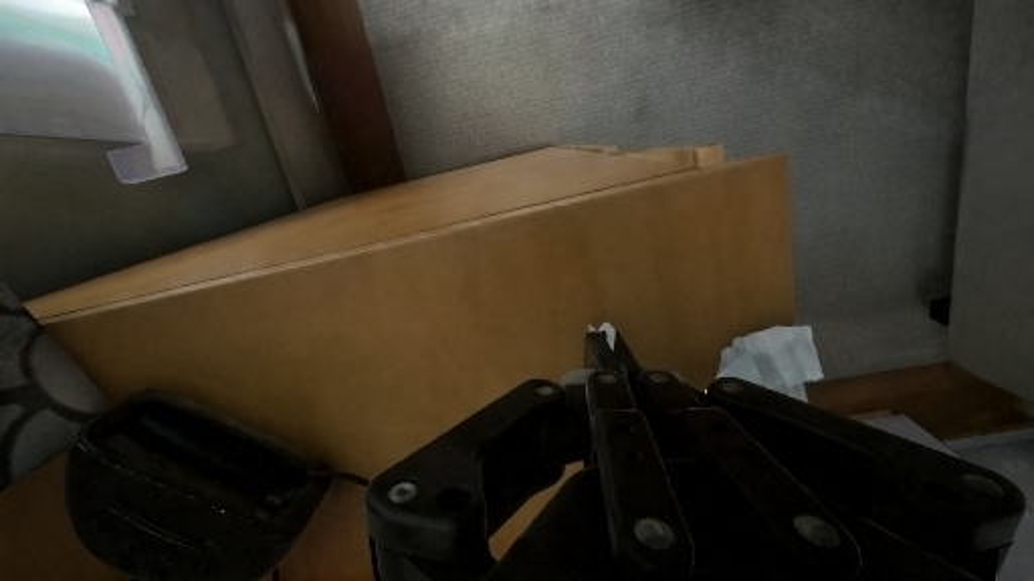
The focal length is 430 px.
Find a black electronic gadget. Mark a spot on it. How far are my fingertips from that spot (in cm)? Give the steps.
Where the fingertips would meet: pixel (600, 353), depth: about 16.9 cm
Black electronic gadget: pixel (126, 489), depth: about 16.6 cm
Ahead = object depth - fingertip depth = 16.6 - 16.9 = -0.3 cm
Right of the fingertips: about -18.4 cm
Down from the fingertips: about 5.2 cm
Straight-line distance = sqrt(ahead^2 + right^2 + down^2) = sqrt((-0.3)^2 + (-18.4)^2 + 5.2^2) = 19.1 cm
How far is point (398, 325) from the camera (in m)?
0.196
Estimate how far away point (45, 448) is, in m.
0.175
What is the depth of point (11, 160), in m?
0.342
